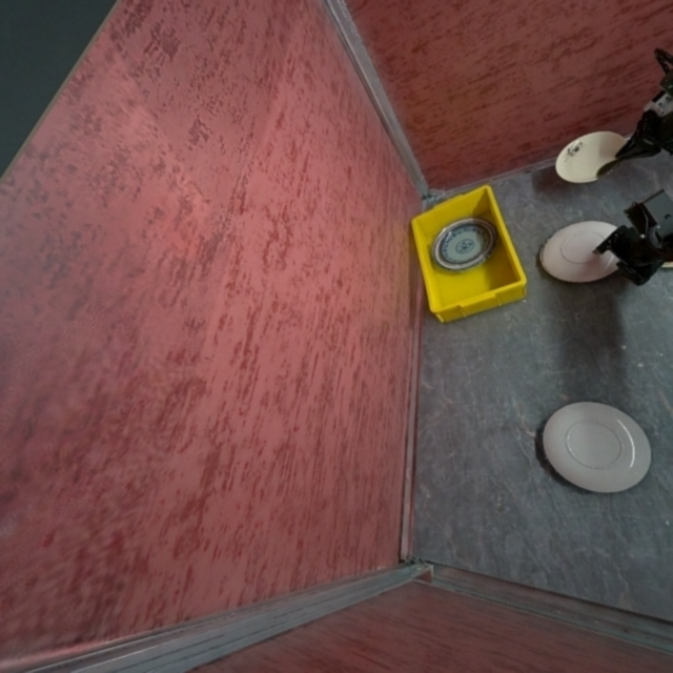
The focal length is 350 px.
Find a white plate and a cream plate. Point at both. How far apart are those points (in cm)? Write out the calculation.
White plate: at (612, 452), depth ≈ 69.8 cm
Cream plate: at (591, 166), depth ≈ 91.4 cm
Gap across the image ≈ 68.2 cm
Depth gap = 91.4 - 69.8 = 21.6 cm
Total distance = √(gap across the image² + depth gap²) = √(68.2² + 21.6²) = 71.5 cm
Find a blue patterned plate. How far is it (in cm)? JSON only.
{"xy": [465, 237], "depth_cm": 109.3}
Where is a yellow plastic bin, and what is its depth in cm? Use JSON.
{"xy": [460, 292], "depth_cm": 104.5}
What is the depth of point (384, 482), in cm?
84.5
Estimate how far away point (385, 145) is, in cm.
105.0
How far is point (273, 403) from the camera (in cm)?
53.2
